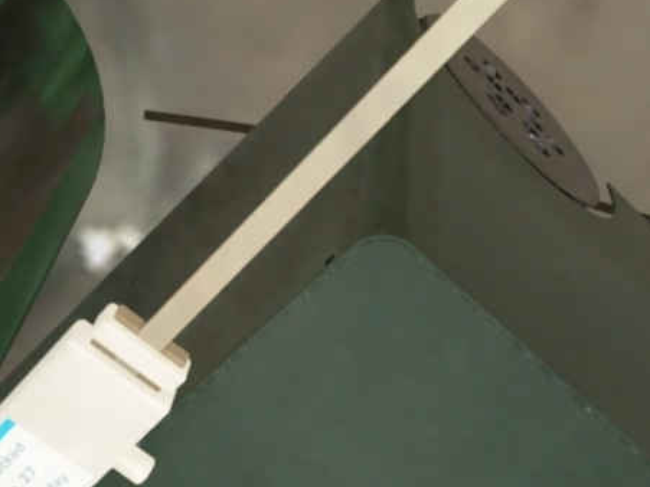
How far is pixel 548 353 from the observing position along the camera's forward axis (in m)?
0.35

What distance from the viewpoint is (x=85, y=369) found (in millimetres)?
286

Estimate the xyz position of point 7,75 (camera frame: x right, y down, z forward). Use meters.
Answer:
(-0.149, -0.079, 0.537)

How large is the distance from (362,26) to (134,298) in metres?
0.17

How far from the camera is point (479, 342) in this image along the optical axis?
345 mm

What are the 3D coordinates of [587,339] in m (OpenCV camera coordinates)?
(0.090, 0.033, 0.394)

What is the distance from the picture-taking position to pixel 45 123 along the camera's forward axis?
1.841 feet

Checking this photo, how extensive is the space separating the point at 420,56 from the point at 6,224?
298 mm

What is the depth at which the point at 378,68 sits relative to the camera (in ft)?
1.53

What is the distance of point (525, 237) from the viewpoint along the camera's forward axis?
421mm

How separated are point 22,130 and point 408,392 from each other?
0.26 m

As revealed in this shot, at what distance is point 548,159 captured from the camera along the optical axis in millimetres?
542

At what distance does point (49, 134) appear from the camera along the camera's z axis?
564 millimetres

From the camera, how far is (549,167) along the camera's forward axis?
0.53 m

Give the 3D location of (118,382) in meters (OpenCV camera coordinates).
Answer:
(-0.052, 0.035, 0.287)
